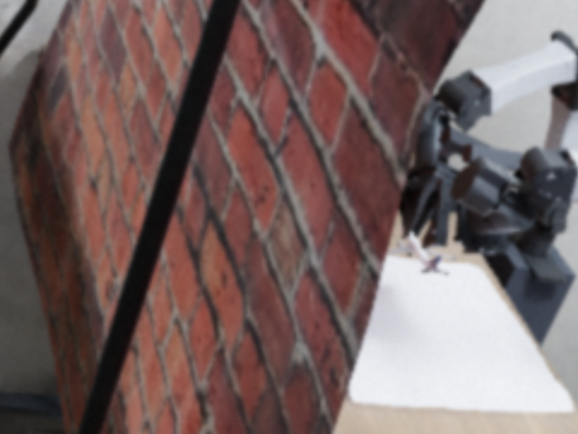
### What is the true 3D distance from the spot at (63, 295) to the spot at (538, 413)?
0.75 m or so.

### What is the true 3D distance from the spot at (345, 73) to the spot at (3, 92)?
1.64 m or so.

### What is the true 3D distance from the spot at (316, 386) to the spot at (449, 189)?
0.88 m or so.

